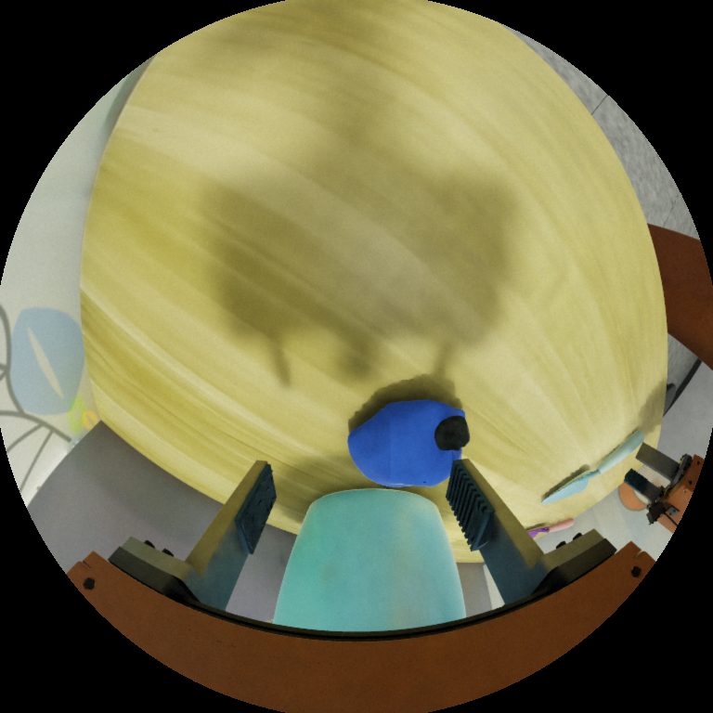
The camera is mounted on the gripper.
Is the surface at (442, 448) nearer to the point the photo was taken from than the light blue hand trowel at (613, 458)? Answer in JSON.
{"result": true}
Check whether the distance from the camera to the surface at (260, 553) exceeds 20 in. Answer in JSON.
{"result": false}
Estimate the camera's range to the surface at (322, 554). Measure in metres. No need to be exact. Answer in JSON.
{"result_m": 0.16}
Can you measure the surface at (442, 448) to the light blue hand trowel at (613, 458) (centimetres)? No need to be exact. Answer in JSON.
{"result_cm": 35}
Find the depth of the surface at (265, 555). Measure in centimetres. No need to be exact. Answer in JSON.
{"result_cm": 28}
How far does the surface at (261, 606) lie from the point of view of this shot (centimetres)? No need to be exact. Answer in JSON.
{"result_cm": 21}
